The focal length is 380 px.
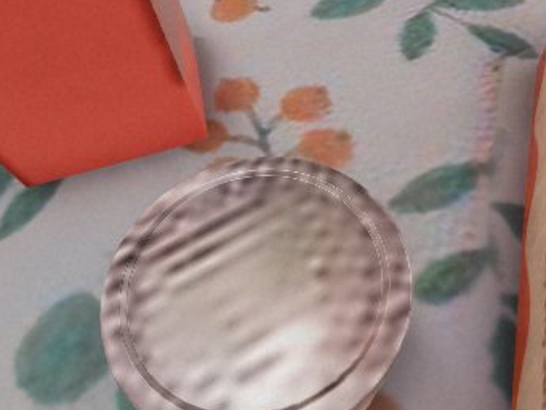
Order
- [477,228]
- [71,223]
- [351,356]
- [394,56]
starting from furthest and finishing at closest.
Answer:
[394,56], [71,223], [477,228], [351,356]

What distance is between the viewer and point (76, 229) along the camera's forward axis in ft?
0.43

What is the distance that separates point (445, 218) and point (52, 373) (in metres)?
0.12

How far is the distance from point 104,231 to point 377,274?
0.319 ft

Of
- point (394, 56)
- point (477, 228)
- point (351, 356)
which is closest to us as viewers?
point (351, 356)

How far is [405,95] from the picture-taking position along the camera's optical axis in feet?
0.46

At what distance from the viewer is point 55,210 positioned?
0.14 m

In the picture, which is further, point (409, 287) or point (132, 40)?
point (132, 40)

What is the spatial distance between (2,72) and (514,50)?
168 mm

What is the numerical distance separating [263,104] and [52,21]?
7.0cm

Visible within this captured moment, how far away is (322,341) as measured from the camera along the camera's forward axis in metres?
0.06

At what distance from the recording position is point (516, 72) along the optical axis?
0.457 feet

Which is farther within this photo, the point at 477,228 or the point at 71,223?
the point at 71,223

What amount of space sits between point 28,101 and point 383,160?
0.363 feet

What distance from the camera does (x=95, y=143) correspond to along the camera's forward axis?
137 millimetres

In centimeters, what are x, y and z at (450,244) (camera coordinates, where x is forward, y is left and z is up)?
(10.5, -4.9, -1.1)

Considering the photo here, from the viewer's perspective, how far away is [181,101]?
13.1cm

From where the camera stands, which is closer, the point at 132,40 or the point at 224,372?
the point at 224,372

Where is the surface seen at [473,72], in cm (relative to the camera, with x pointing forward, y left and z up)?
(14.3, -7.2, 4.6)

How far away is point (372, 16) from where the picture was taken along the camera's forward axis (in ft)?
0.56

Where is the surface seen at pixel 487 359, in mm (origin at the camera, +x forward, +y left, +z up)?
(86, -51, -37)

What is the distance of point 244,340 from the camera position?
60mm

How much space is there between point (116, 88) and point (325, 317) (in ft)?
0.33
